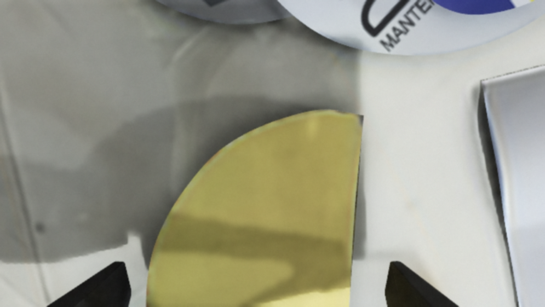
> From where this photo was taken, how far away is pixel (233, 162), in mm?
That's 107 mm.
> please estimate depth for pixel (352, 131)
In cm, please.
Approximately 11.3 cm.
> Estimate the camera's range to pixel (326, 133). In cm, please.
Depth: 11.1 cm.
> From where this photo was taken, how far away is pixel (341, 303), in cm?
12.9 cm.
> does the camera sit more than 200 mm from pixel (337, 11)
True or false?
false
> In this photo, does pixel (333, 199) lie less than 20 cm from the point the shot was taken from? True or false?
true
